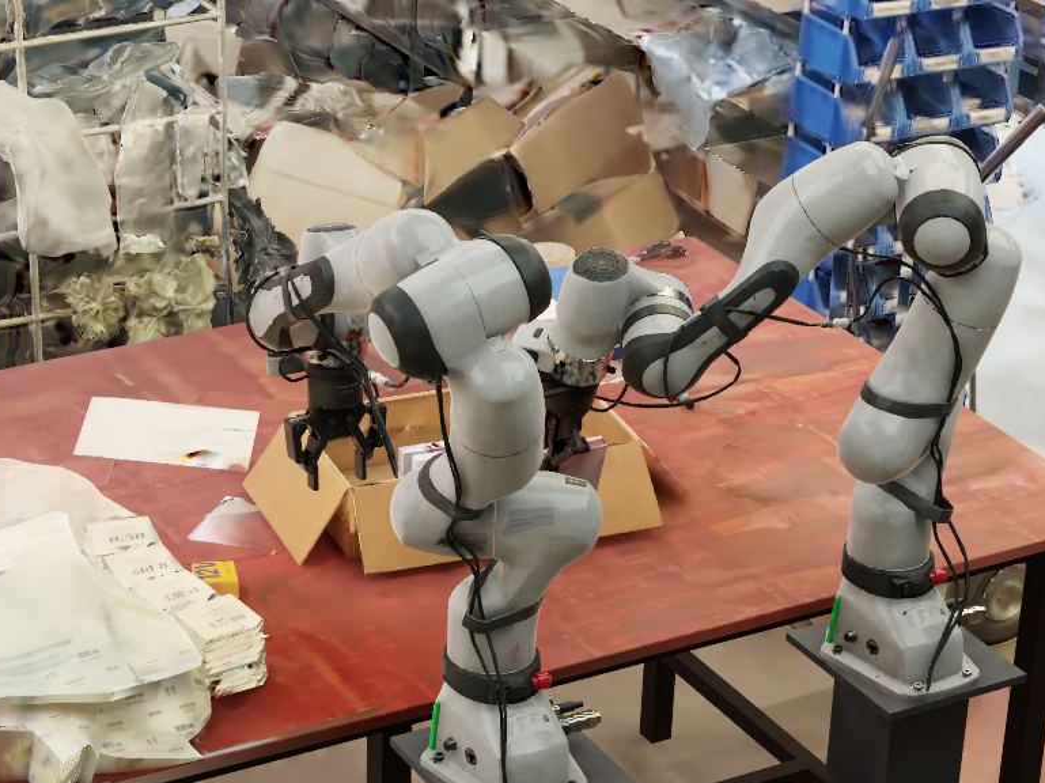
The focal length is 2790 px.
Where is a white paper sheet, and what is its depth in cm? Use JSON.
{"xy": [144, 428], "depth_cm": 436.2}
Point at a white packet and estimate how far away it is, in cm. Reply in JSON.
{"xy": [105, 537], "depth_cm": 381.9}
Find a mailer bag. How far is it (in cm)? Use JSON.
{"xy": [60, 621], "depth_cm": 348.5}
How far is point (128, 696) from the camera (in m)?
3.514
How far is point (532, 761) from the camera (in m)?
3.413
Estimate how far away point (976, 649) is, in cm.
379.5
